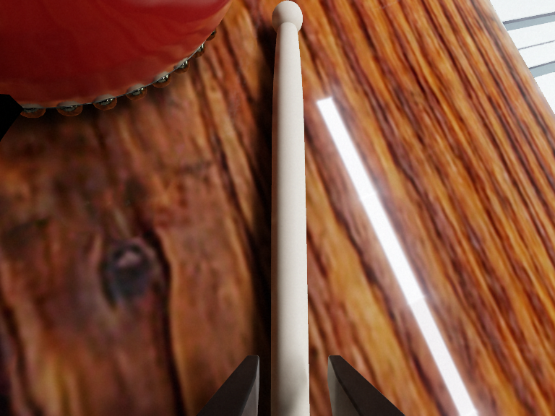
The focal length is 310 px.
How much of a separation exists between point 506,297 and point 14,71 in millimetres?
227

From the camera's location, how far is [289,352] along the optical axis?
11.4 cm

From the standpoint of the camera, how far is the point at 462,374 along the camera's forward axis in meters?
0.15

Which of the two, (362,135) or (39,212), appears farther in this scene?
(362,135)

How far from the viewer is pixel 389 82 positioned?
7.14 inches

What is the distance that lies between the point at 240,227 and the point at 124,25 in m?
0.08

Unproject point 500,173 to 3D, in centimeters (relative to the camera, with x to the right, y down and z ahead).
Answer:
(13.5, -2.1, 18.7)

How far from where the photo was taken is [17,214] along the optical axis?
0.381 feet

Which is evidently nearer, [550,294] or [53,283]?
[53,283]

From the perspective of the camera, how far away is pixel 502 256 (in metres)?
0.17

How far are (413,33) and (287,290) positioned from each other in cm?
18.3

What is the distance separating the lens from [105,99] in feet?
0.39

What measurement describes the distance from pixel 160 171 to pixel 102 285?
5.1 centimetres

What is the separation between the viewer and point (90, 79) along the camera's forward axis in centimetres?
9.5

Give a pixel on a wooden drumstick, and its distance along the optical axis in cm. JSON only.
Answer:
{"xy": [290, 175], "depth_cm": 13.1}

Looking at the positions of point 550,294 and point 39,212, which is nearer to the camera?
point 39,212

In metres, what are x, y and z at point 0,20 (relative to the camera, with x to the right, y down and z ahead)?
(-0.061, -0.041, 0.068)

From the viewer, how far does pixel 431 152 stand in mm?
177
